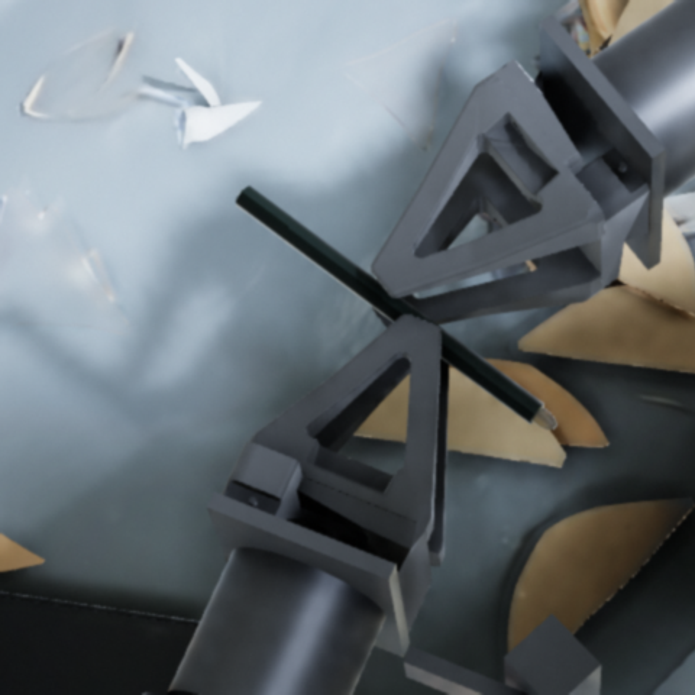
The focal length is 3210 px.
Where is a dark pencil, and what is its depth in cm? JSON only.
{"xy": [300, 238], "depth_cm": 113.6}
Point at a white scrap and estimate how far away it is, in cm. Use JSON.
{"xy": [197, 128], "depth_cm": 132.2}
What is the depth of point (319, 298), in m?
1.301
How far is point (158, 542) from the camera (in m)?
1.265
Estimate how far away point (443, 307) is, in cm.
115.9
